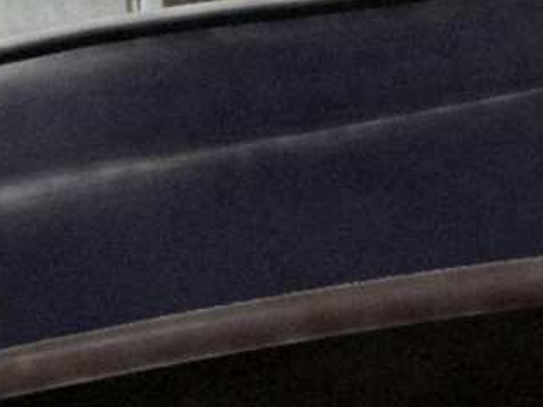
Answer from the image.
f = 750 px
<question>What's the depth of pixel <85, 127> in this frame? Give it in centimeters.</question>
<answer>It's roughly 7.7 cm from the lens.</answer>
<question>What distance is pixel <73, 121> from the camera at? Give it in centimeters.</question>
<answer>About 7.8 cm from the camera.</answer>
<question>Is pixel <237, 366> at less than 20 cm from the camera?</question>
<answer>Yes.</answer>
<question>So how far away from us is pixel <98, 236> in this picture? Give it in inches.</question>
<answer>About 2.1 in from the camera.</answer>
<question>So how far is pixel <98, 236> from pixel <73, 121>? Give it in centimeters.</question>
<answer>Somewhere around 2.8 cm.</answer>
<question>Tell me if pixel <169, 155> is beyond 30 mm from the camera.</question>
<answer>Yes.</answer>
